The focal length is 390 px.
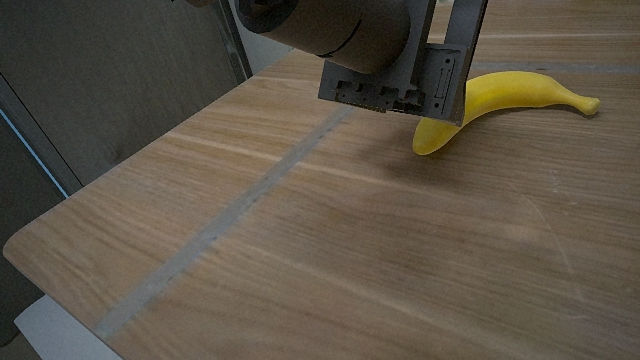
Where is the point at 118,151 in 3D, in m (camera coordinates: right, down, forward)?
(-0.876, -0.124, 1.705)

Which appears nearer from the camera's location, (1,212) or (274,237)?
(274,237)

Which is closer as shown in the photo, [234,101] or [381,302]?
[381,302]

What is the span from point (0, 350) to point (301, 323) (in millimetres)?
1728

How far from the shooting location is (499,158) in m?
0.334

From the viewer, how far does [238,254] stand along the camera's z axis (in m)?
0.310

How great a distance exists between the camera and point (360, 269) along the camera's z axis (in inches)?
10.70

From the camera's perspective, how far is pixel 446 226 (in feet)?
0.938

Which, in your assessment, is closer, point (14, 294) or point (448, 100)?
point (448, 100)

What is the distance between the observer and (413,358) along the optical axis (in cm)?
21.5

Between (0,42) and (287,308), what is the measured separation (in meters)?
1.580

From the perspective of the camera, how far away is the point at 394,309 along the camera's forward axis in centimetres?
24.1

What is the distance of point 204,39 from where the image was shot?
1.945 metres

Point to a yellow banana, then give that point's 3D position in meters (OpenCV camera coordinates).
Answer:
[504,88], at (0.175, -0.087, 0.372)

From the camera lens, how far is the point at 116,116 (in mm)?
1669

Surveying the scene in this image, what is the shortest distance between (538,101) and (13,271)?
1.739m

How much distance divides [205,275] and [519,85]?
0.328m

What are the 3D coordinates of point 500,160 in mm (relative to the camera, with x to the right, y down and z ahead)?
(153, -16, 332)
